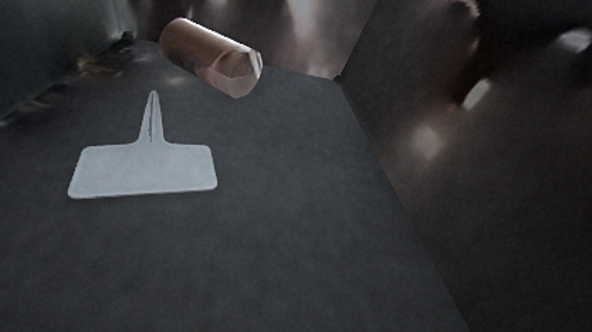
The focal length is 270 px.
Query: Which one is farther, camera-wise: the tag @ (92, 169) or the cylinder @ (212, 48)?
A. the tag B. the cylinder
Result: B
Query: In the actual world, the cylinder @ (212, 48) is how far from the tag @ (92, 169)?
A. 11.8 centimeters B. 37.4 centimeters C. 21.0 centimeters
Result: A
Query: Actual length of the cylinder @ (212, 48), please.
A. 4.2 centimeters B. 41.6 centimeters C. 9.0 centimeters D. 19.3 centimeters
Result: C
Query: How wide is the cylinder @ (212, 48), for grasping purposes?
A. 9.4 centimeters B. 5.9 centimeters C. 3.7 centimeters
Result: C
